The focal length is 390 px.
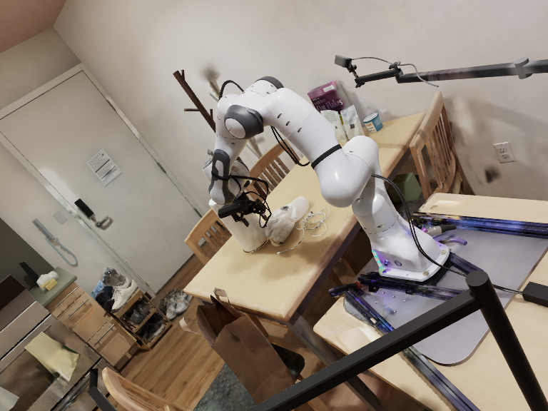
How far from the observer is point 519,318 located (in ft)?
2.99

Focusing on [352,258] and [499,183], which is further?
[352,258]

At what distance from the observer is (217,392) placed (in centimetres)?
167.3

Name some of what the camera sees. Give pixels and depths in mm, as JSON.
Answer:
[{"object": "chair", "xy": [201, 231], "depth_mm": 2211}, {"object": "white charging cable", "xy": [310, 215], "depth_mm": 1764}, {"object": "small white pouch", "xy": [349, 119], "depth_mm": 2157}, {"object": "yogurt cup", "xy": [377, 125], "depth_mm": 2100}, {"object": "off-white cap", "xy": [281, 221], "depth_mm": 1742}, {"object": "brown paper bag", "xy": [247, 346], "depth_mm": 1404}]

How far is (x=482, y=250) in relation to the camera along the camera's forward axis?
1116mm

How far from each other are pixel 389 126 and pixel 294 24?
2.444 ft

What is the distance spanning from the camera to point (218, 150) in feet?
4.15

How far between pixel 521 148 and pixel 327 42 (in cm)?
108.6

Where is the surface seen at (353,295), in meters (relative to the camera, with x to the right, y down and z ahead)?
(0.251, 0.283, 1.245)

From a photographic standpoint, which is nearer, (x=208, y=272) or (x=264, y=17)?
(x=208, y=272)

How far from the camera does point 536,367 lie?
810mm

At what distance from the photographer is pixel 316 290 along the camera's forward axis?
146.8 centimetres

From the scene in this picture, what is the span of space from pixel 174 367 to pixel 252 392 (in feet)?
5.25

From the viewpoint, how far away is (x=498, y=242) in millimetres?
1105

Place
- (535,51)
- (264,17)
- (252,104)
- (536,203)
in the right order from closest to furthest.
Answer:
1. (252,104)
2. (536,203)
3. (535,51)
4. (264,17)

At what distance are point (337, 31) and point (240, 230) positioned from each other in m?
1.12

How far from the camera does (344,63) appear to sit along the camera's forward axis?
146.5cm

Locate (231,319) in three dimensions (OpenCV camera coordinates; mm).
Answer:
(-177, 473, 1638)
